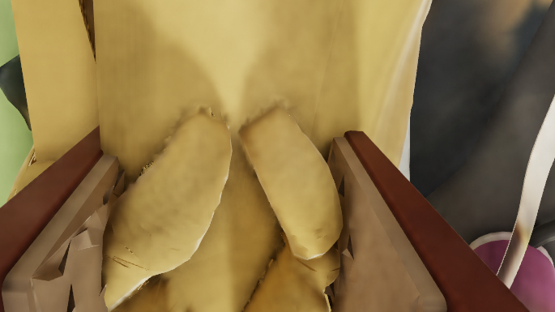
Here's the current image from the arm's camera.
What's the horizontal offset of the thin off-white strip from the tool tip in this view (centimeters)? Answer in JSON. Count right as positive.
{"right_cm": 7.7}

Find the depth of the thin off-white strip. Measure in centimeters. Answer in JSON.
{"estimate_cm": 10.7}

